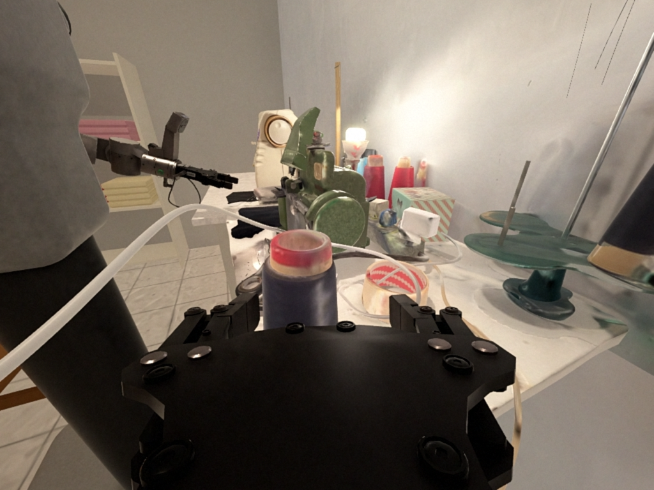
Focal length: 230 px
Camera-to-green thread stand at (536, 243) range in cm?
31.1
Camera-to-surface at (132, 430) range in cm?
42.0
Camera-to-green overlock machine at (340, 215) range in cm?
37.8
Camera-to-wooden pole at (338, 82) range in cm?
75.8
